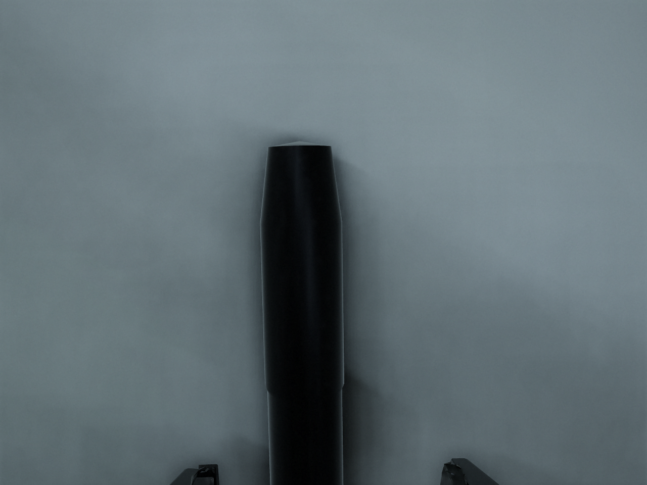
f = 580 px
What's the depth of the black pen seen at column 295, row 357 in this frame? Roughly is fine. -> 9 cm
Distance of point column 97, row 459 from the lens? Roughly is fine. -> 11 cm
